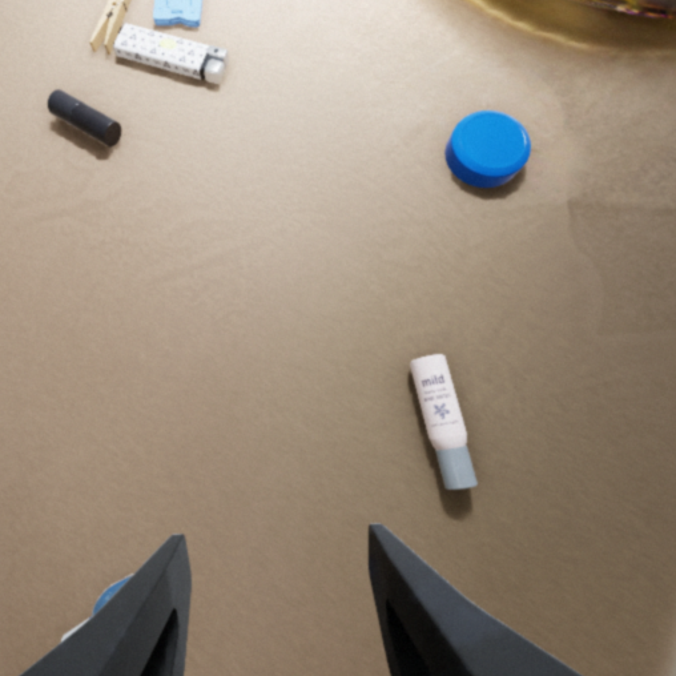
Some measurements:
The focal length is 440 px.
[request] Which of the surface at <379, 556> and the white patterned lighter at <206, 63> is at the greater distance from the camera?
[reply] The white patterned lighter at <206, 63>
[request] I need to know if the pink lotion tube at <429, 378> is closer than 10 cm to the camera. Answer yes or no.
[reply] No
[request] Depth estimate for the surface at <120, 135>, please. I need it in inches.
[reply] Approximately 11.0 in
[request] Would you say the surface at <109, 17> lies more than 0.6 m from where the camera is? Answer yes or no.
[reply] No
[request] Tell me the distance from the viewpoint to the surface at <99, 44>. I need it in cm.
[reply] Approximately 29.6 cm
